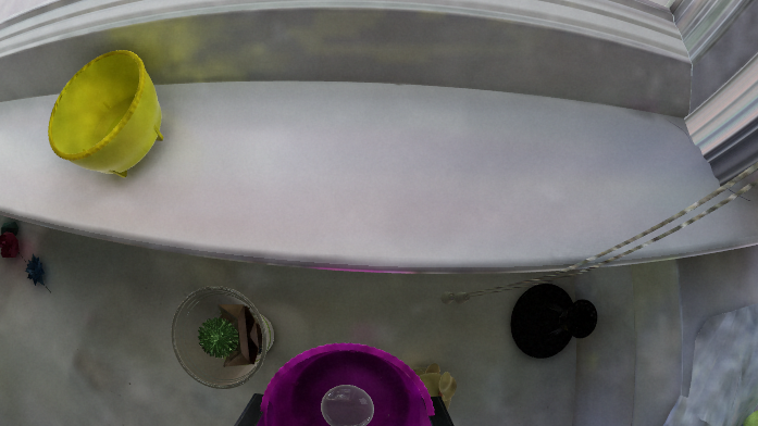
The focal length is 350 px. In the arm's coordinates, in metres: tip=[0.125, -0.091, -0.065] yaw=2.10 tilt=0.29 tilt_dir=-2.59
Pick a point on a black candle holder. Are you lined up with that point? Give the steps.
Black candle holder: at (545, 331)
Spot straight below the gripper: (348, 412)
Offset right in the picture ≈ 0.219 m
Offset up in the picture ≈ 0.008 m
Picture right, in the arm's axes = (cos(yaw), sin(yaw)) = (cos(2.10), sin(2.10)) = (-0.505, 0.863)
Picture up, in the arm's axes = (-sin(yaw), cos(yaw)) = (-0.863, -0.505)
Move = offset right · picture right + offset up · picture up = 0.219 · (-0.505, 0.863) + 0.008 · (-0.863, -0.505) = (-0.117, 0.185) m
New position = tip + move = (0.125, -0.091) + (-0.117, 0.185) = (0.008, 0.094) m
Length of the move = √((-0.117)² + 0.185²) = 0.219 m
Lined up (within 0.02 m)? 0.219 ≥ 0.02, so no
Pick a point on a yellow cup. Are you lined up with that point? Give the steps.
Yellow cup: at (119, 116)
Spot straight below the gripper: (348, 412)
Offset right in the picture ≈ -0.126 m
Offset up in the picture ≈ 0.131 m
Picture right, in the arm's axes = (cos(yaw), sin(yaw)) = (cos(2.10), sin(2.10)) = (-0.505, 0.863)
Picture up, in the arm's axes = (-sin(yaw), cos(yaw)) = (-0.863, -0.505)
Move = offset right · picture right + offset up · picture up = -0.126 · (-0.505, 0.863) + 0.131 · (-0.863, -0.505) = (-0.049, -0.175) m
New position = tip + move = (0.125, -0.091) + (-0.049, -0.175) = (0.076, -0.266) m
Length of the move = √((-0.049)² + (-0.175)²) = 0.182 m
Lined up (within 0.02 m)? 0.182 ≥ 0.02, so no
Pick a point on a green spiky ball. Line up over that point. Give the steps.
Green spiky ball: at (211, 335)
Spot straight below the gripper: (348, 412)
Offset right in the picture ≈ -0.134 m
Offset up in the picture ≈ 0.016 m
Picture right, in the arm's axes = (cos(yaw), sin(yaw)) = (cos(2.10), sin(2.10)) = (-0.505, 0.863)
Picture up, in the arm's axes = (-sin(yaw), cos(yaw)) = (-0.863, -0.505)
Move = offset right · picture right + offset up · picture up = -0.134 · (-0.505, 0.863) + 0.016 · (-0.863, -0.505) = (0.054, -0.124) m
New position = tip + move = (0.125, -0.091) + (0.054, -0.124) = (0.179, -0.215) m
Length of the move = √(0.054² + (-0.124)²) = 0.135 m
Lined up already (within 0.02 m)? 0.135 ≥ 0.02, so no
